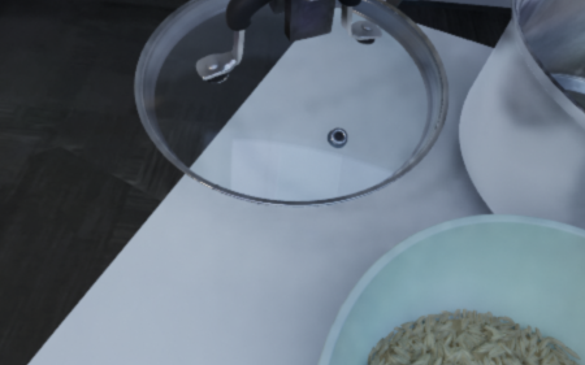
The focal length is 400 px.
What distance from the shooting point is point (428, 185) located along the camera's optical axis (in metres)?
0.247

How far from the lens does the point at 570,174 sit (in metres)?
0.171

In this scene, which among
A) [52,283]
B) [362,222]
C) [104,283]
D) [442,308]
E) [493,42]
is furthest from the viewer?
[493,42]

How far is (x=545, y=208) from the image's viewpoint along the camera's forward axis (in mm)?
190

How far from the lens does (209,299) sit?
20.5 cm

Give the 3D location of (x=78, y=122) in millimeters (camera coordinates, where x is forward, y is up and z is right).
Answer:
(1039, 157, -560)

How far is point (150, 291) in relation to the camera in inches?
8.08

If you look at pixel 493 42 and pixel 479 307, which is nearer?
pixel 479 307

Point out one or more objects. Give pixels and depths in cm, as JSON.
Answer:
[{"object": "glass pot lid", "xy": [302, 95], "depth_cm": 18.7}]

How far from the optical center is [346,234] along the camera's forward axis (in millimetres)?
227

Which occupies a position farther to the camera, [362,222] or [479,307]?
[362,222]

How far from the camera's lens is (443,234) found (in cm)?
15.0

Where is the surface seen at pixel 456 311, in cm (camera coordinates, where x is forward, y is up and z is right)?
(18.6, -5.7, 7.3)

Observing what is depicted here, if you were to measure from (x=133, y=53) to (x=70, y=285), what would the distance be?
692 mm

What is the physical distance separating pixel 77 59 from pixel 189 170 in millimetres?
1200

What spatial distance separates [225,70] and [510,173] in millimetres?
147

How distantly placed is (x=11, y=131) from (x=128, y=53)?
1.247 ft

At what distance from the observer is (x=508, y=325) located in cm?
18.5
